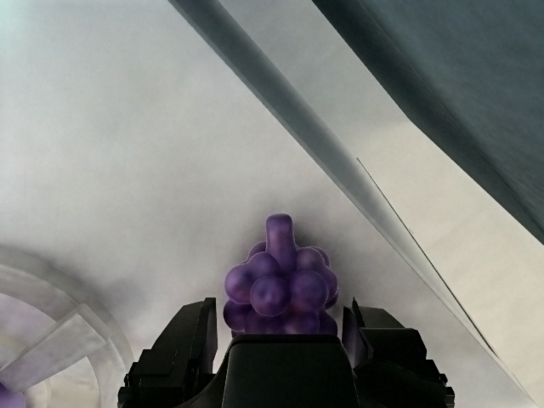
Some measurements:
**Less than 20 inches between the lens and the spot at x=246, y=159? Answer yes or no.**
Yes.

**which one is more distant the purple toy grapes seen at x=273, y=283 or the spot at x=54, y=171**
The spot at x=54, y=171.

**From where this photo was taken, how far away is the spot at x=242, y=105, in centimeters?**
18.9 centimeters.

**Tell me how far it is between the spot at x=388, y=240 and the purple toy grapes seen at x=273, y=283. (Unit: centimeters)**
6.5 centimeters.

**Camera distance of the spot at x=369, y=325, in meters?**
0.169 meters.

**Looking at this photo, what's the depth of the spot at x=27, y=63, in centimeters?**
18.4 centimeters.

